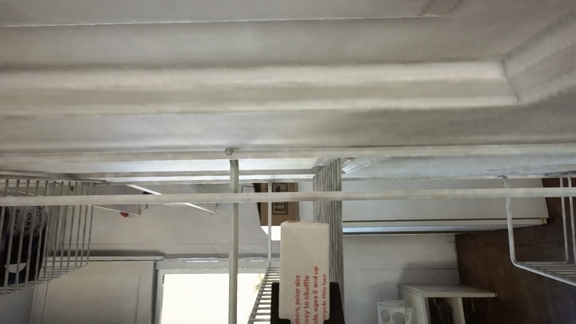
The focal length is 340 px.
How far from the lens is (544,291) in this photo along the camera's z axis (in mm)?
1072

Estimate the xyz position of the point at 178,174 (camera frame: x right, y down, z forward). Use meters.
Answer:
(-0.134, 0.015, 0.417)

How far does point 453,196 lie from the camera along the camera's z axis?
174 millimetres

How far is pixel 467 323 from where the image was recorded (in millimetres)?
1533

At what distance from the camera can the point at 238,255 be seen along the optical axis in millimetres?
1654

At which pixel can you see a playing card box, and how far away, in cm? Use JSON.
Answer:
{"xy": [298, 286], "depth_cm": 11.2}

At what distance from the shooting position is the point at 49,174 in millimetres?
414

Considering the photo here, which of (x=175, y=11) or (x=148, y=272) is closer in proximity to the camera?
(x=175, y=11)

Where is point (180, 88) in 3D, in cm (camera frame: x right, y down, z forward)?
(-2.9, -2.0, 9.1)

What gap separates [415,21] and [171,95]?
63mm

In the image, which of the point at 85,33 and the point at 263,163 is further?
the point at 263,163

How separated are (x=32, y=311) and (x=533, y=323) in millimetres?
2007

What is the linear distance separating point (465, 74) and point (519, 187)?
1.213 meters

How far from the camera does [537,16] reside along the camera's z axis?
0.212 ft

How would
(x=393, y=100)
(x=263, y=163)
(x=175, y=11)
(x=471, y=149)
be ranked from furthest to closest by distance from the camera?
(x=263, y=163) → (x=471, y=149) → (x=393, y=100) → (x=175, y=11)

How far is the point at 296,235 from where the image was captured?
0.115m

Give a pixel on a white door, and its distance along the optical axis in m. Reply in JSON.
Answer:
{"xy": [516, 84], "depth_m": 0.089}

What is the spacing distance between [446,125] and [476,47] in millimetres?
48

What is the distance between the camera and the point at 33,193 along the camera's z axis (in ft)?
3.313
